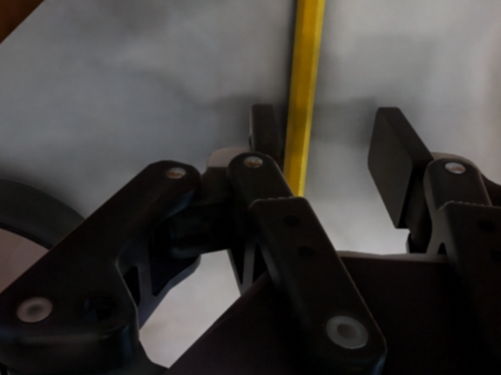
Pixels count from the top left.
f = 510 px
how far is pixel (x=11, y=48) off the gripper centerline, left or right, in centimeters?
Left: 9.8 centimeters
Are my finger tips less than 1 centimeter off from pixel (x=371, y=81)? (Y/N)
N
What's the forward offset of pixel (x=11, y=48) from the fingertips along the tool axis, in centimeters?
~0.9 centimeters
